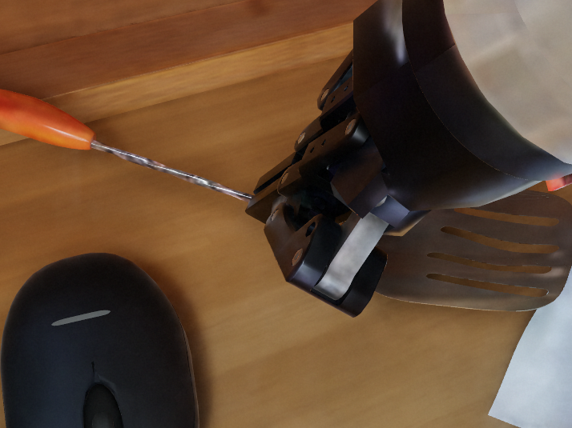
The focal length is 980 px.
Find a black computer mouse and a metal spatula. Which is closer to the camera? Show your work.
Black computer mouse: at (78, 360), depth ≈ 31.9 cm
Metal spatula: at (396, 278), depth ≈ 38.8 cm
Depths: 31.9 < 38.8
Answer: black computer mouse
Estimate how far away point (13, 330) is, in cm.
32.9
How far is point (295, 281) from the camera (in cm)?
30.1
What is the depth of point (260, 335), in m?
0.372
